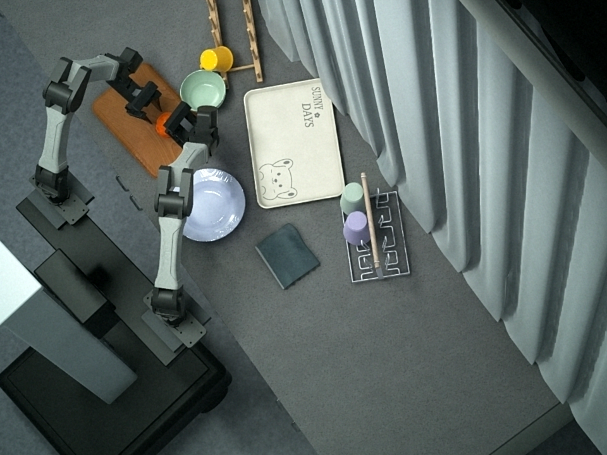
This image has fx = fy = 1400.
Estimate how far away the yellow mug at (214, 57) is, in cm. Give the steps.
Real size ≈ 9.9 cm
Edges: (201, 56), (233, 60)
Apparent size = sqrt((233 - 201)^2 + (60 - 56)^2) = 32 px
Depth = focal length * real size / apparent size = 1400 * 9.9 / 32 = 433.1 cm
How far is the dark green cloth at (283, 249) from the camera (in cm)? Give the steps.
Real size ≈ 15.4 cm
Edges: (272, 233), (301, 276)
Apparent size = sqrt((301 - 272)^2 + (276 - 233)^2) = 52 px
Depth = focal length * real size / apparent size = 1400 * 15.4 / 52 = 414.6 cm
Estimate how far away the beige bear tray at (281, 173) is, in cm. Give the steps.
Real size ≈ 25.9 cm
Edges: (250, 150), (336, 136)
Apparent size = sqrt((336 - 250)^2 + (150 - 136)^2) = 87 px
Depth = focal length * real size / apparent size = 1400 * 25.9 / 87 = 416.8 cm
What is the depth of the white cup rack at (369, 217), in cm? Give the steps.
Real size ≈ 30.6 cm
Edges: (365, 172), (381, 279)
Apparent size = sqrt((381 - 365)^2 + (279 - 172)^2) = 108 px
Depth = focal length * real size / apparent size = 1400 * 30.6 / 108 = 396.7 cm
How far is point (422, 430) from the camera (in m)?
3.840
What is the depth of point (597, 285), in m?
2.757
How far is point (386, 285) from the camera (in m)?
3.980
